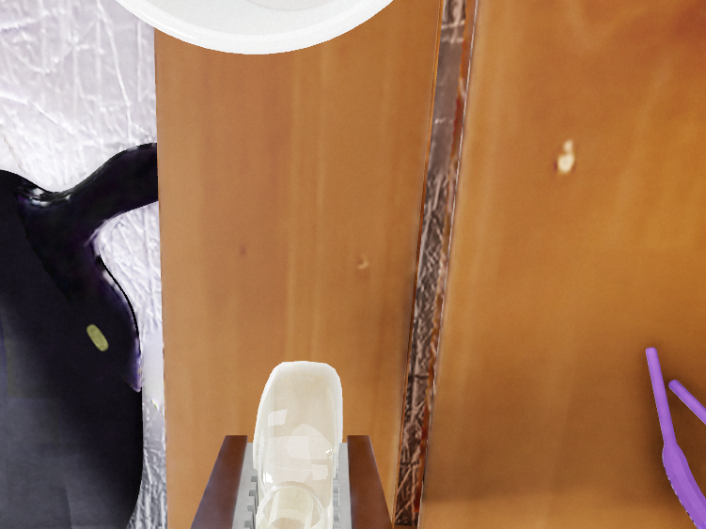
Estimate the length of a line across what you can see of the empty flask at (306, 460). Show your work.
True size ~ 1.6 cm
Opposite edges: (253, 460), (337, 460)
Size in the image = 337 - 253 = 84 px
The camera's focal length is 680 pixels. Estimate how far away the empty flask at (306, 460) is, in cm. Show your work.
Distance from the camera = focal length * true size / size in the image = 680 * 1.6 / 84 = 13.0 cm
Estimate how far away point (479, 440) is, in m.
0.148
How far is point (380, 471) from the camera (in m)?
0.208
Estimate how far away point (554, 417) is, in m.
0.145
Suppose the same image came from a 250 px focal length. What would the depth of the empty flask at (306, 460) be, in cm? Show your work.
Distance from the camera = focal length * true size / size in the image = 250 * 1.6 / 84 = 4.8 cm
